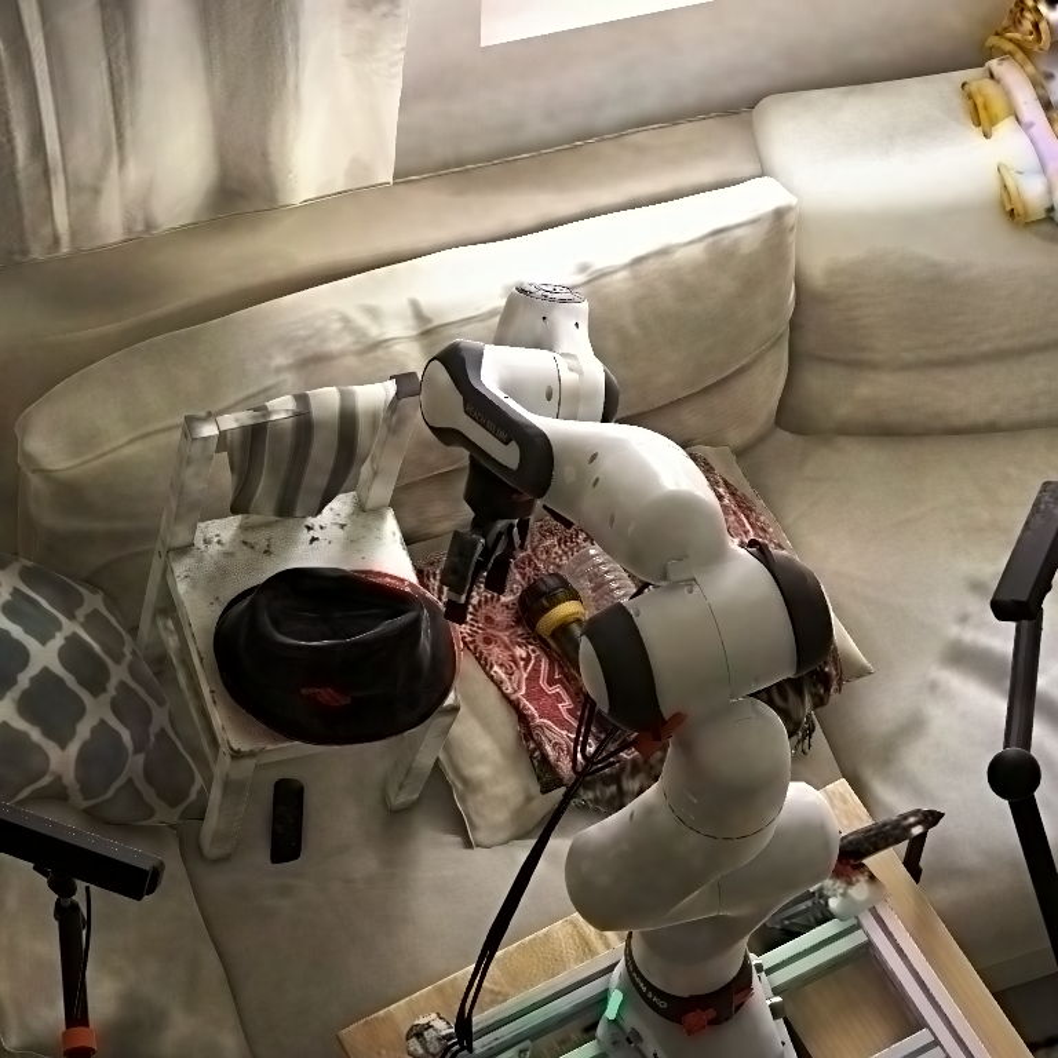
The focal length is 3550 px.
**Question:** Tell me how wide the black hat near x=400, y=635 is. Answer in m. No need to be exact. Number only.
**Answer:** 0.2

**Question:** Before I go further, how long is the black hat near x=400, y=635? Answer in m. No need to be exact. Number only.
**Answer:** 0.3

